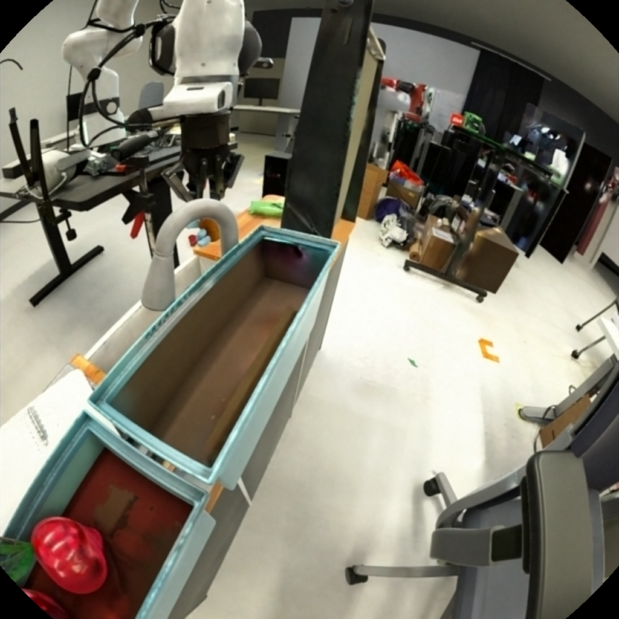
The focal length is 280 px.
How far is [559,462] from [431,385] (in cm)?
94.2

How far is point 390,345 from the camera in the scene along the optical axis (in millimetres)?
1220

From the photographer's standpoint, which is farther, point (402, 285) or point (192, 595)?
point (402, 285)

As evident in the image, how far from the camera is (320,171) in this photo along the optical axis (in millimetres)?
375

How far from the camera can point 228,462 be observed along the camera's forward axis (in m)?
0.151

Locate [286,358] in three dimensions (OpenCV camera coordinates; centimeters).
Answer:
(-2.0, 4.2, 23.4)

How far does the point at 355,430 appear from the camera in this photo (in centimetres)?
90.0

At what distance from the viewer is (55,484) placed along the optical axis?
0.093m

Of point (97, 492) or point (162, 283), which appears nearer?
point (97, 492)

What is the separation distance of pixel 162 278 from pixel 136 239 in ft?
5.773

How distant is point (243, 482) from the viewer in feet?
1.400

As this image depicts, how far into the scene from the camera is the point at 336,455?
2.700 feet

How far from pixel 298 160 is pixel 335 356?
875mm

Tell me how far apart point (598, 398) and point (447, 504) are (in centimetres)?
66.4

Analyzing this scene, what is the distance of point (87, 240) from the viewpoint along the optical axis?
4.998ft

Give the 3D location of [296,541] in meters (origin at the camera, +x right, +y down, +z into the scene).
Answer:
(-0.037, 0.667, 0.598)

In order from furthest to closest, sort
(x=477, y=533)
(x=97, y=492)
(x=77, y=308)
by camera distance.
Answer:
(x=77, y=308) > (x=477, y=533) > (x=97, y=492)
